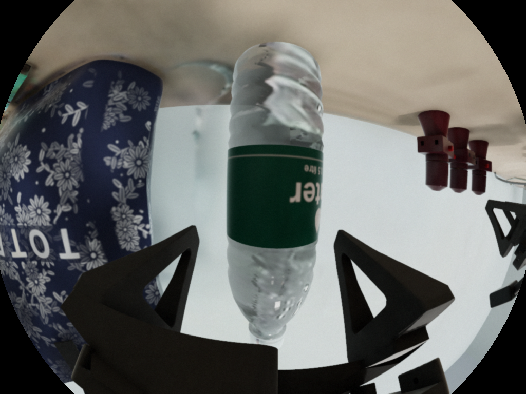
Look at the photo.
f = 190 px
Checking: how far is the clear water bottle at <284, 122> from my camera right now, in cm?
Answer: 8.8 cm
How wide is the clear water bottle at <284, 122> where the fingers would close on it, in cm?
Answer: 5.4 cm
